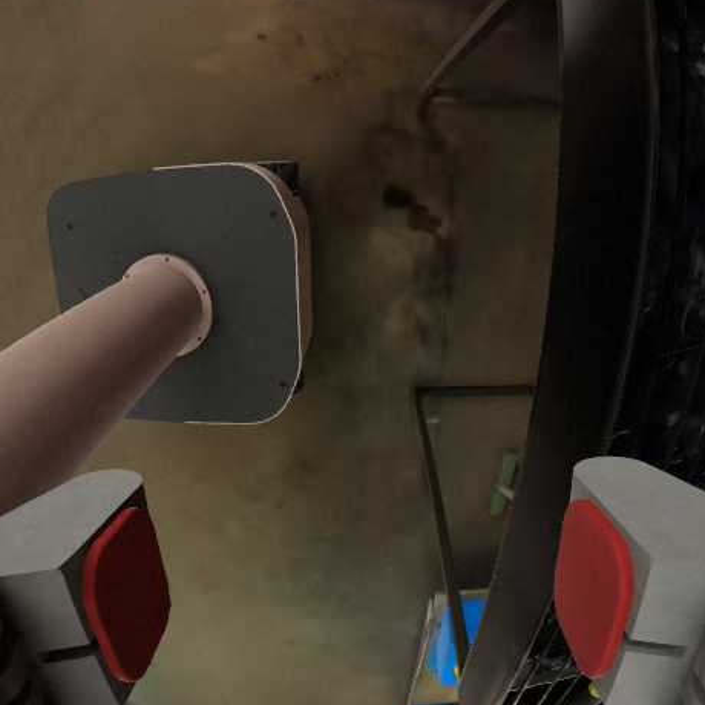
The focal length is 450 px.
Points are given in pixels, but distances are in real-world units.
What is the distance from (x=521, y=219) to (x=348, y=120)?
0.44 m

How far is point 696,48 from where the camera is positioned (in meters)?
0.15

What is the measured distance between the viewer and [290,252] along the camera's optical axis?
730 mm

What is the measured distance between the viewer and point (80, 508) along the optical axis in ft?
0.24

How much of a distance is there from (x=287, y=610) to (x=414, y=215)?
1417mm

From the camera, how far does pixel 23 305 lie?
1035 millimetres

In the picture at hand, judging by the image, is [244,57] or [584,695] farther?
[244,57]

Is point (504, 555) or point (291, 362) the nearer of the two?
point (504, 555)

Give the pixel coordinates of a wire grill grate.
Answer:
[655,362]

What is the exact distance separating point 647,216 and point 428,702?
2.00m

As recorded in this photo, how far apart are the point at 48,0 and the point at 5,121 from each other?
1.111ft

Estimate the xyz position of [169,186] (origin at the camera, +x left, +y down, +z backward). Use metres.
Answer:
(0.311, -0.279, -0.686)

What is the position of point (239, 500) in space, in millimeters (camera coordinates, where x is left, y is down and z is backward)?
(335, 437, -1261)

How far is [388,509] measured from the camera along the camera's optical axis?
1.26m

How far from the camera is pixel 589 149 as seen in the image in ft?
0.56

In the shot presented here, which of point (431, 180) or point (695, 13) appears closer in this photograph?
point (695, 13)

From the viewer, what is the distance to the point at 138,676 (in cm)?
6.4

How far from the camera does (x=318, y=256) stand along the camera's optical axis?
98.2 centimetres
